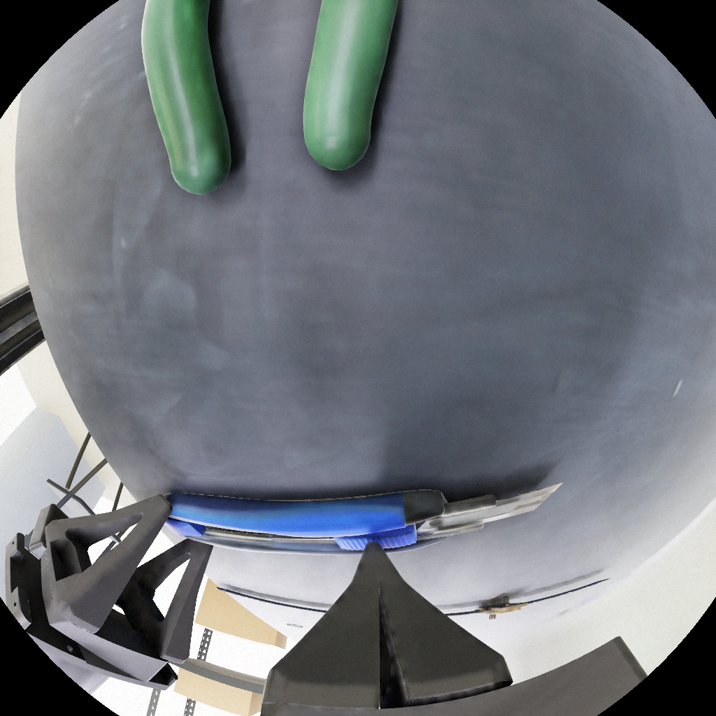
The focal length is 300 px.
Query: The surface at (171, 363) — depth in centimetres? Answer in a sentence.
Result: The estimated depth of the surface at (171, 363) from the camera is 8.2cm.
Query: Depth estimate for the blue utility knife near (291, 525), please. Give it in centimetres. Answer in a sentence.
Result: The estimated depth of the blue utility knife near (291, 525) from the camera is 10.1cm.
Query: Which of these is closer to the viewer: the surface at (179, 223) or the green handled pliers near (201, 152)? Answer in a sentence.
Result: Of the green handled pliers near (201, 152) and the surface at (179, 223), the one nearer the lens is the green handled pliers near (201, 152).
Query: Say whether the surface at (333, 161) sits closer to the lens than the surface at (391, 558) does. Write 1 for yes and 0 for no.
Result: 1
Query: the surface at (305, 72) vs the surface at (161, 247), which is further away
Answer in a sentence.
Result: From the camera's viewpoint, the farther of the surface at (305, 72) and the surface at (161, 247) is the surface at (161, 247).
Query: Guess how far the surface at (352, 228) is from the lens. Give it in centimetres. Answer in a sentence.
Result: The depth of the surface at (352, 228) is 6.1cm.
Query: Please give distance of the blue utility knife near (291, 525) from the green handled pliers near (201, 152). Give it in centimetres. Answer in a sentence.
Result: The real-world distance between the blue utility knife near (291, 525) and the green handled pliers near (201, 152) is approximately 12.0cm.
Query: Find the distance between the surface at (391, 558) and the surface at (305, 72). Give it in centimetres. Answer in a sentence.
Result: Between the surface at (391, 558) and the surface at (305, 72), the distance is 20.8cm.
